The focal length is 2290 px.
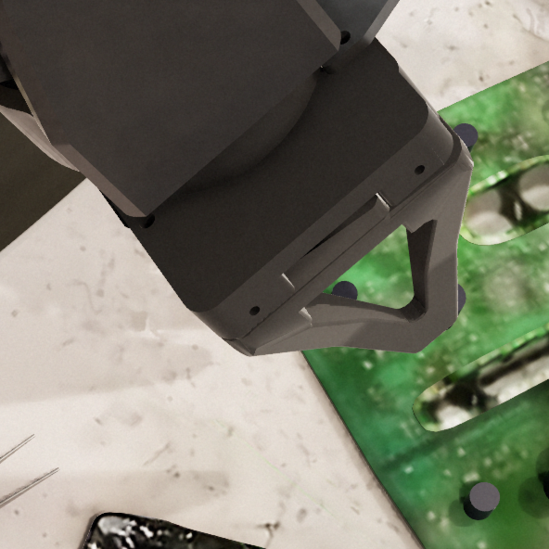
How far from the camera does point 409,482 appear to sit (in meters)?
0.612

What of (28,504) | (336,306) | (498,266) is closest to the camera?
(336,306)

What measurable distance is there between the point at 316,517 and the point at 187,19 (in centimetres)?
20.7

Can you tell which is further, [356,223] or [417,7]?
[417,7]

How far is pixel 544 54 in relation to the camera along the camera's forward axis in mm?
683

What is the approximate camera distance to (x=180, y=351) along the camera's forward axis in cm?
62.1

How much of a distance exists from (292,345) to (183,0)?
0.365ft

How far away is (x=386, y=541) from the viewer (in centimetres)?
60.8

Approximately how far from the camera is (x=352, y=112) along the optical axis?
1.567ft

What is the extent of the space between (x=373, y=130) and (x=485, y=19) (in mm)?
221

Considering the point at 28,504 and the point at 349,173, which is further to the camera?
the point at 28,504

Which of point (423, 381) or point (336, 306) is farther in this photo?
point (423, 381)

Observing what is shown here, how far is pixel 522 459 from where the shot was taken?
620 mm

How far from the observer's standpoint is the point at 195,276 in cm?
47.7

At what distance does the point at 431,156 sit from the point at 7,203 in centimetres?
45.8

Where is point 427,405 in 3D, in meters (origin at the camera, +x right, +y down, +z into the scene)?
(0.042, 0.036, 0.622)

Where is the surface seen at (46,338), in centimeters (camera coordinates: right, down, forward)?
(-6.1, 1.7, 61.6)

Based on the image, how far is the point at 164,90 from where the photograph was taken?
0.444 m

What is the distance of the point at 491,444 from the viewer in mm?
621

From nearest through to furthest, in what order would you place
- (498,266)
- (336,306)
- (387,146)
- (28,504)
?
(387,146) → (336,306) → (28,504) → (498,266)

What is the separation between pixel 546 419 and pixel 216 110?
0.674 ft

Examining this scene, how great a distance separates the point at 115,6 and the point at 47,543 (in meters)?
0.207

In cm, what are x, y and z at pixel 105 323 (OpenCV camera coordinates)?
(-4.6, 1.3, 62.1)
